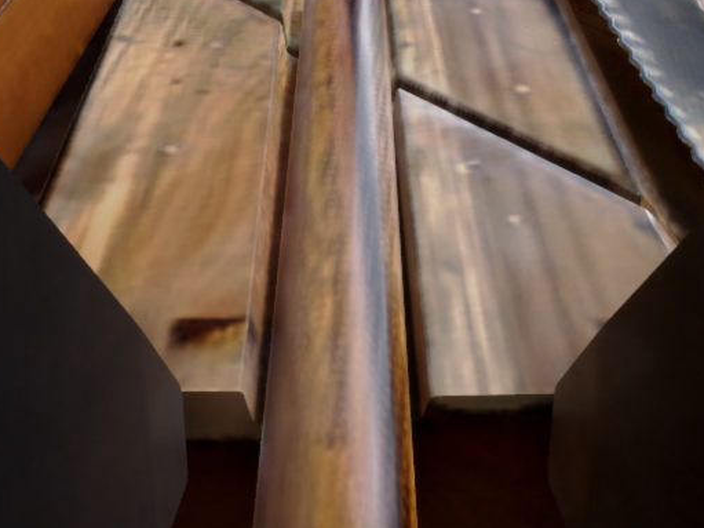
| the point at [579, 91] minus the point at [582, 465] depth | 0.072 m |
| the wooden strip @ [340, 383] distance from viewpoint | 0.098 m |
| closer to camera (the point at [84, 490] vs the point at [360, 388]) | The point at [84, 490] |
